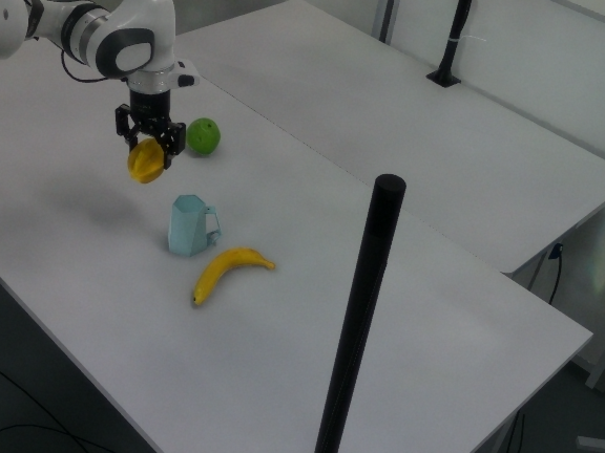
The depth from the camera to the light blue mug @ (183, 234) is 1.57m.
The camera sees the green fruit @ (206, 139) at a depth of 1.83m.
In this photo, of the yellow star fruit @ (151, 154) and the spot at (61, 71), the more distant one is the spot at (61, 71).
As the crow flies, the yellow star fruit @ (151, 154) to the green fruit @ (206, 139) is 0.29m.
